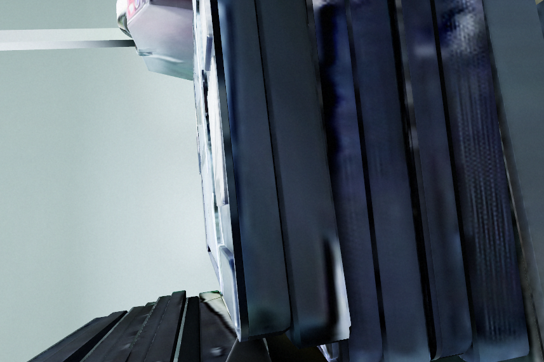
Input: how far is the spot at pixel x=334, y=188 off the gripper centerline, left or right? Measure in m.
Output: Should be 0.023 m right.
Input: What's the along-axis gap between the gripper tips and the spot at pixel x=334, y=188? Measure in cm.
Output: That'd be 0.6 cm.
